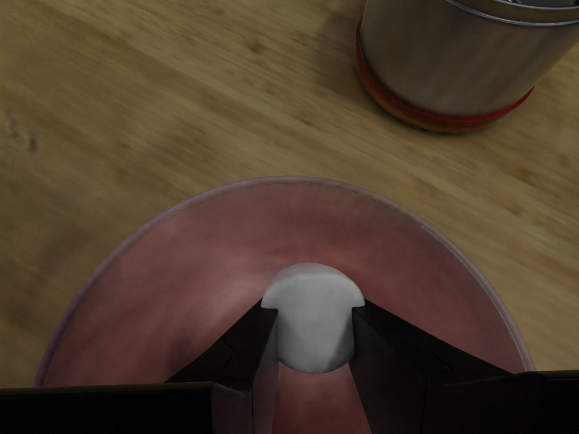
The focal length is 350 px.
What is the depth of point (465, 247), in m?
0.193
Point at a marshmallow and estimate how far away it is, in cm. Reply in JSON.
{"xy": [318, 290], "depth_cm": 9.4}
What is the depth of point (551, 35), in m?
0.149
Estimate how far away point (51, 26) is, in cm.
24.0
